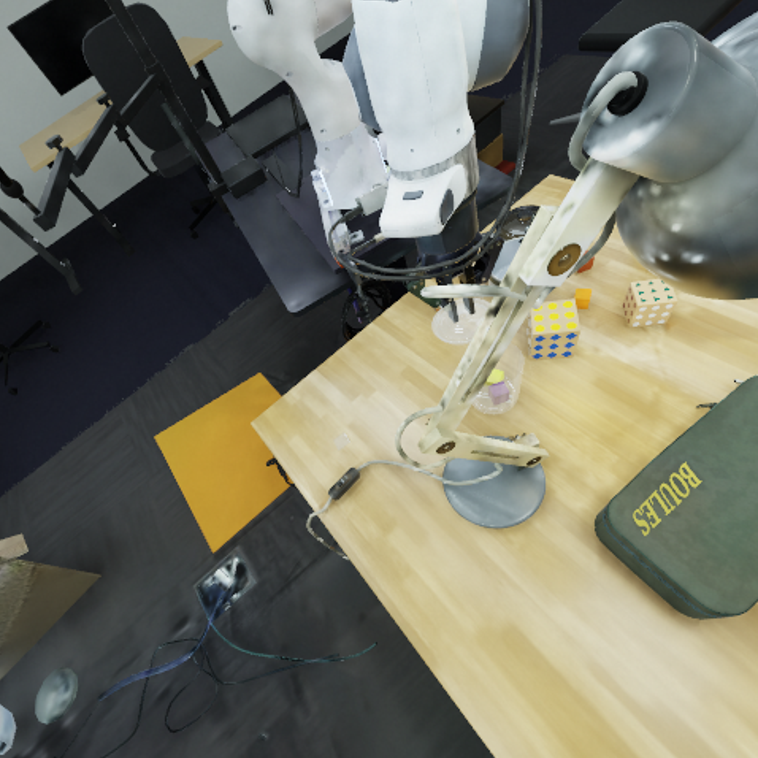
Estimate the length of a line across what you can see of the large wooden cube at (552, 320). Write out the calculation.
Actual size ≈ 9.5 cm
Opposite edges: (550, 301), (556, 357)
Size in the image = √((556 - 550)² + (357 - 301)²) = 56 px
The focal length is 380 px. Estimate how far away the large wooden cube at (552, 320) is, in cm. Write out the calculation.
Depth = focal length · actual size / size in the image = 380 · 9.5 / 56 = 64.5 cm
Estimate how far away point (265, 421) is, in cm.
79.5
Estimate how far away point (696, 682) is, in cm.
42.4
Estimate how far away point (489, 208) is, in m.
2.040
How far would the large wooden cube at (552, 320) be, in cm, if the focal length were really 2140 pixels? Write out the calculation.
Depth = focal length · actual size / size in the image = 2140 · 9.5 / 56 = 363.0 cm
